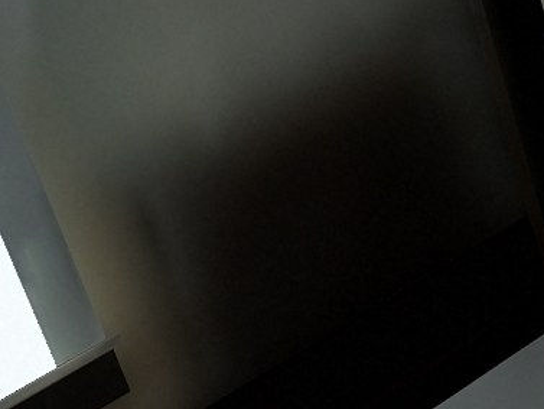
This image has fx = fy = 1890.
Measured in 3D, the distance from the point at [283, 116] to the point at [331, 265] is 0.36 m.
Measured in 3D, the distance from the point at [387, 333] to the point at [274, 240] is 0.38 m.
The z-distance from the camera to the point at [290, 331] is 4.02 m.
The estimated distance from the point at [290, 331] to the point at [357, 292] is 0.18 m.
